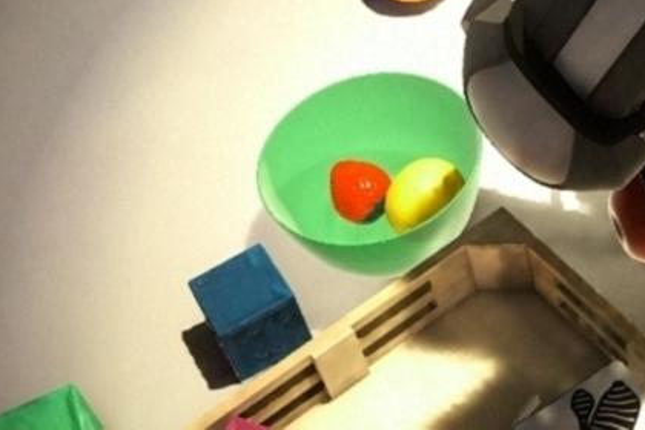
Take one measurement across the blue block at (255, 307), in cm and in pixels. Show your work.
Real span ≈ 5.5 cm
Edge pixels: (213, 332), (290, 288)
Span in the image = √((290 − 213)² + (332 − 288)²) = 89 px
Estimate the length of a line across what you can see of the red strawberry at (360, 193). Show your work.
Real span ≈ 4.3 cm
Edge pixels: (360, 161), (360, 223)
Span in the image = 223 − 161 = 62 px
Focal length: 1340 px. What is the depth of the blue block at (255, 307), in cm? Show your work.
Depth = focal length × real span / span in the image = 1340 × 5.5 / 89 = 82.8 cm
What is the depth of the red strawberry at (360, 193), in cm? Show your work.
Depth = focal length × real span / span in the image = 1340 × 4.3 / 62 = 92.9 cm
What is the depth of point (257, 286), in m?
0.868
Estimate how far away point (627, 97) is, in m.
0.515
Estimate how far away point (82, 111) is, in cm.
108.2
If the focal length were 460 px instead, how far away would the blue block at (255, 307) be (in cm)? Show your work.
Depth = focal length × real span / span in the image = 460 × 5.5 / 89 = 28.4 cm
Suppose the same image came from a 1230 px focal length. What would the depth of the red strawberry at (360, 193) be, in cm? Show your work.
Depth = focal length × real span / span in the image = 1230 × 4.3 / 62 = 85.3 cm
